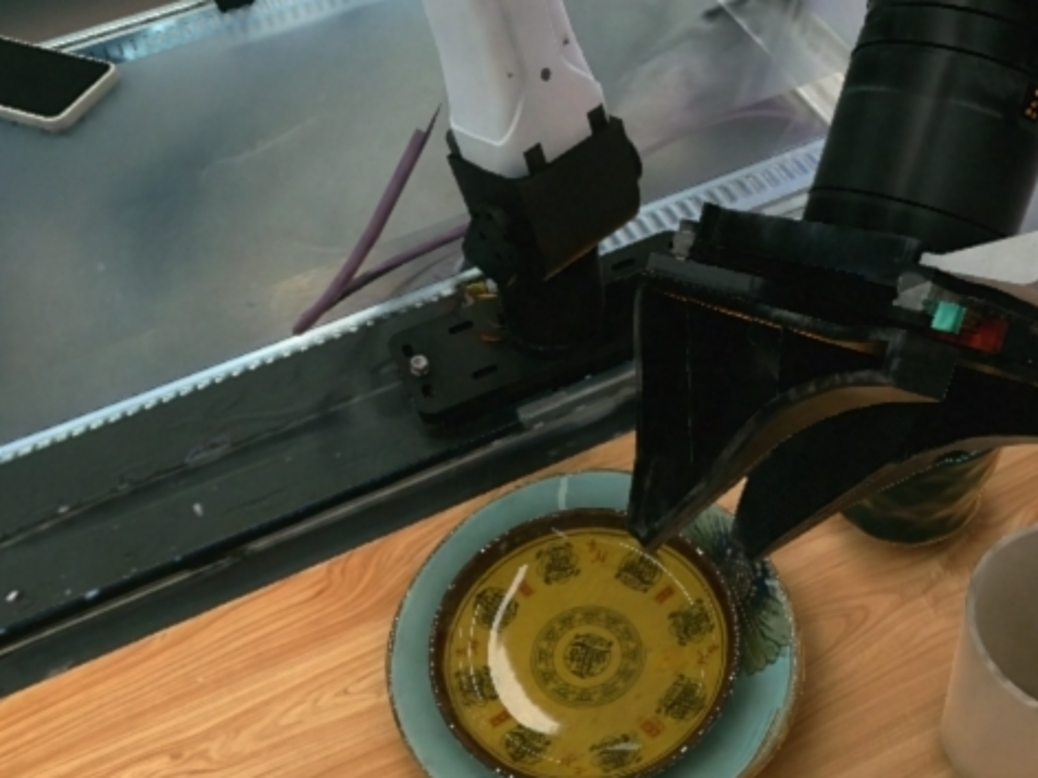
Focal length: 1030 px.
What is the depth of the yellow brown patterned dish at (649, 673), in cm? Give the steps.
True span: about 15.1 cm
Opposite edges: (428, 650), (740, 650)
Span in the image = 740 - 428 = 312 px
Depth = focal length * true span / span in the image = 1030 * 15.1 / 312 = 49.8 cm
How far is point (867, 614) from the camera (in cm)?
54.1
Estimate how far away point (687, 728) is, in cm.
47.9
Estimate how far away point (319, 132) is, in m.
0.769
